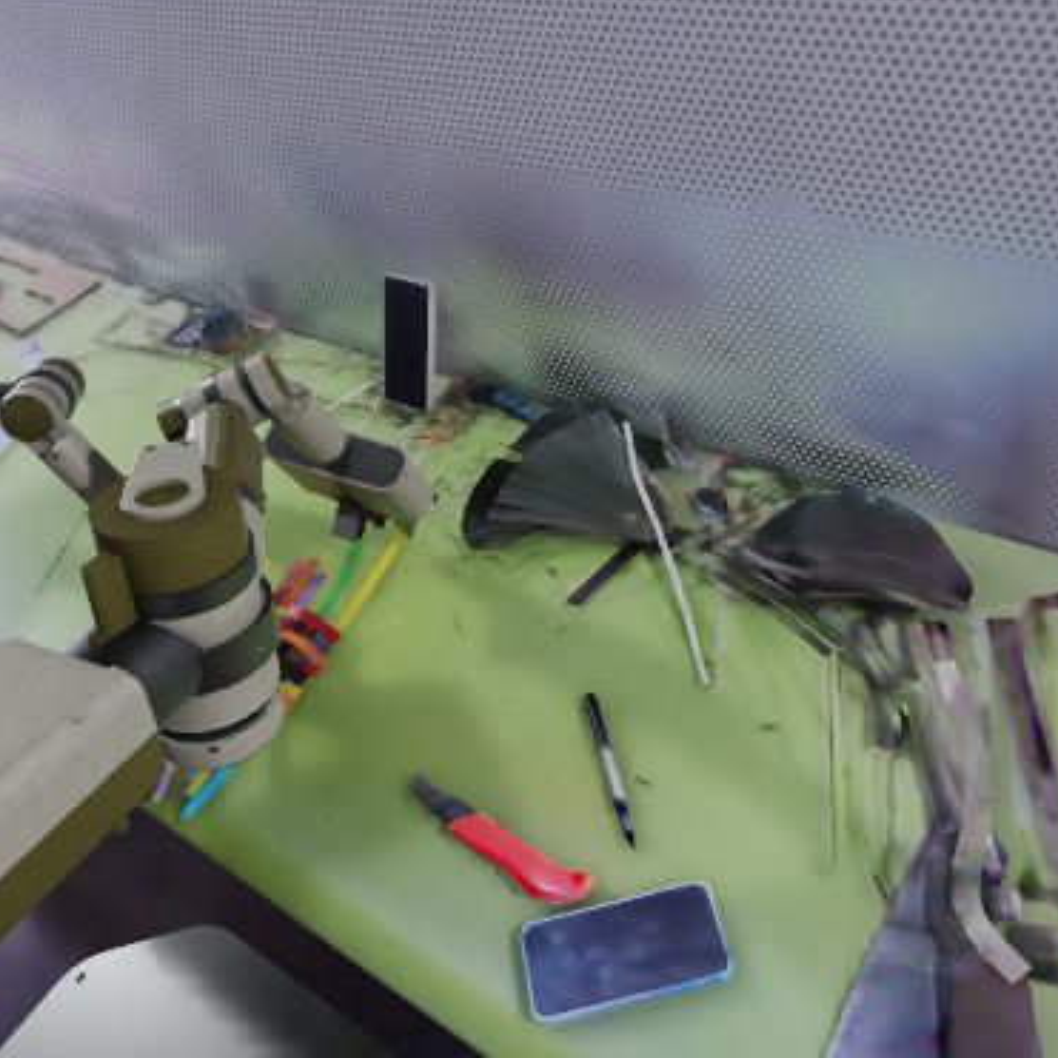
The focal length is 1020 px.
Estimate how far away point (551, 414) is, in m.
1.215
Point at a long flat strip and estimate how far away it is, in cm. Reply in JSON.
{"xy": [1045, 794], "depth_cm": 81.0}
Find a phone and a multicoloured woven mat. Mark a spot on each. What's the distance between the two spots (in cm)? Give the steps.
Phone: pixel (674, 925), depth ≈ 77.9 cm
Multicoloured woven mat: pixel (306, 665), depth ≈ 103.8 cm
Difference across the image ≈ 37.2 cm
Depth difference = 103.8 - 77.9 = 25.9 cm
Straight-line distance = √(difference across the image² + depth difference²) = √(37.2² + 25.9²) = 45.3 cm
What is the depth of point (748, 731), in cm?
90.1
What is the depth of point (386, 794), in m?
0.920
